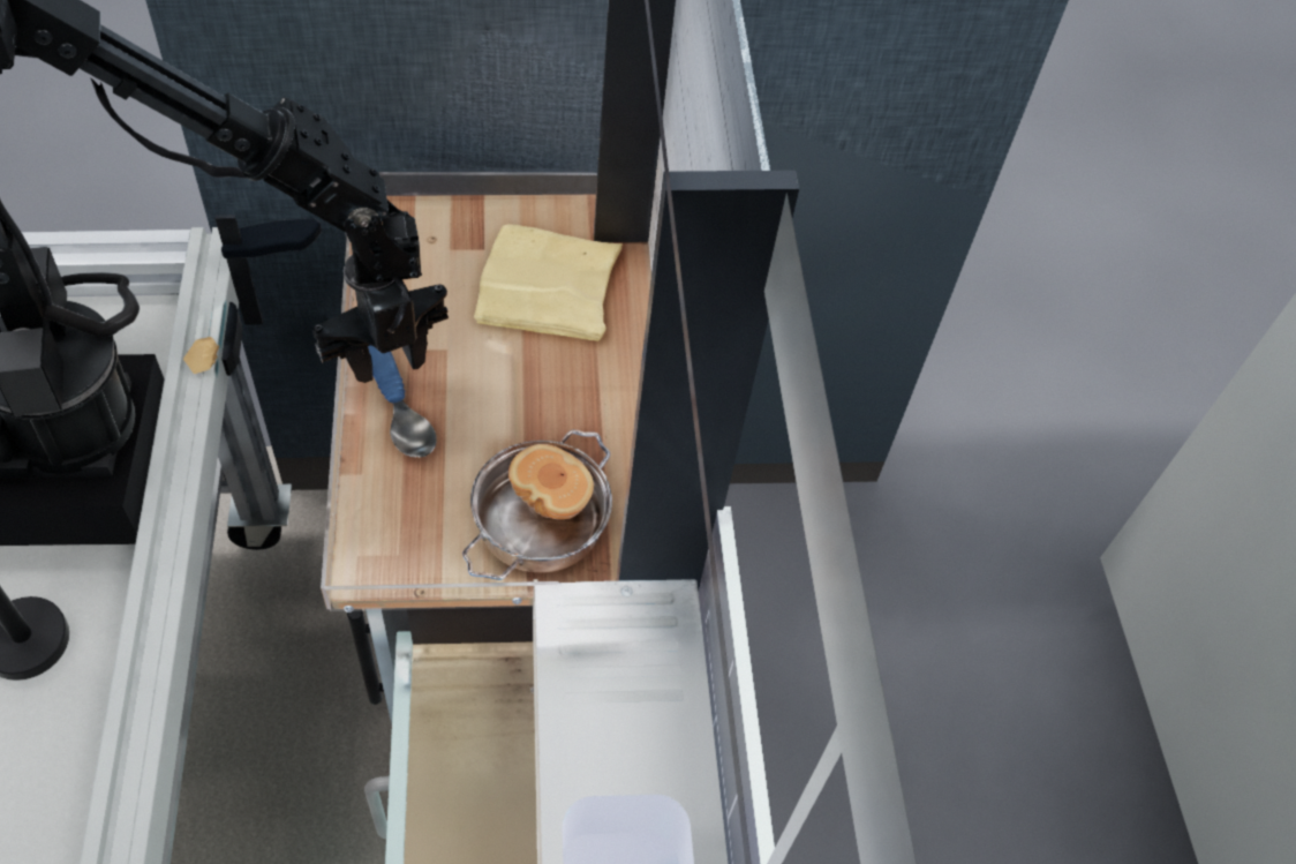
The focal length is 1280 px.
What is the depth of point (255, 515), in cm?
141.5
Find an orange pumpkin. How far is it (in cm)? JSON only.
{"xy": [567, 483], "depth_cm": 90.1}
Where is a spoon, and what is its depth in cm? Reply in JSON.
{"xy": [408, 437], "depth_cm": 95.6}
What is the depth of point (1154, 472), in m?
1.573
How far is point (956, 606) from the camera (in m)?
1.460
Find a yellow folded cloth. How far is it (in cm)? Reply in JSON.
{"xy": [542, 300], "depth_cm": 103.0}
